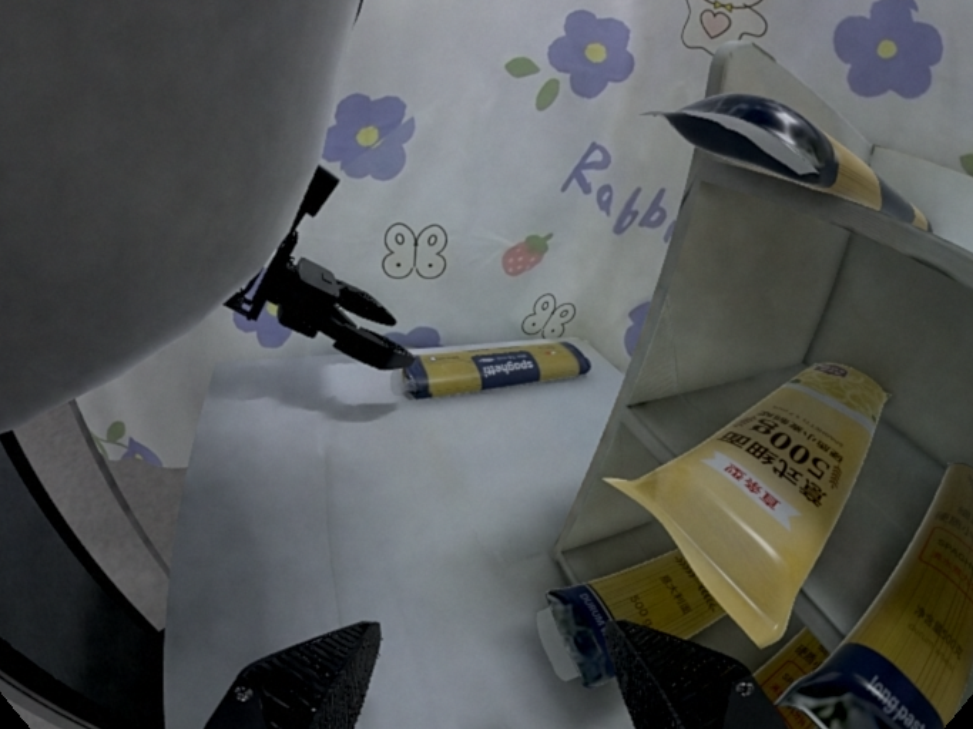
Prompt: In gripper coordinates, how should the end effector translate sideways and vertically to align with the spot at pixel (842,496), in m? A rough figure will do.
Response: right by 0.17 metres / up by 0.02 metres

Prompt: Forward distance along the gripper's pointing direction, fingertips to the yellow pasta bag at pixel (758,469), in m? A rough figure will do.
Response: 0.03 metres

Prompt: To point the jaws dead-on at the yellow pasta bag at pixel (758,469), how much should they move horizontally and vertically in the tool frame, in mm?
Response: right by 123 millimetres / up by 39 millimetres

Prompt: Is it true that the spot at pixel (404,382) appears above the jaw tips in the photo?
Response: yes

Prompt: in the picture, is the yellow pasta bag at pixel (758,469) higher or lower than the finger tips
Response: higher

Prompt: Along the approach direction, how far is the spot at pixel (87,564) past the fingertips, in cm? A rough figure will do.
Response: 6 centimetres

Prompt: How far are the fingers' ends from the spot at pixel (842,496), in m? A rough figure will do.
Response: 0.17 metres

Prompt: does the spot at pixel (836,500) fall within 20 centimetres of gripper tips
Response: yes

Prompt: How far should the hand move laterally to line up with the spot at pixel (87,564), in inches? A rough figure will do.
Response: left by 13 inches

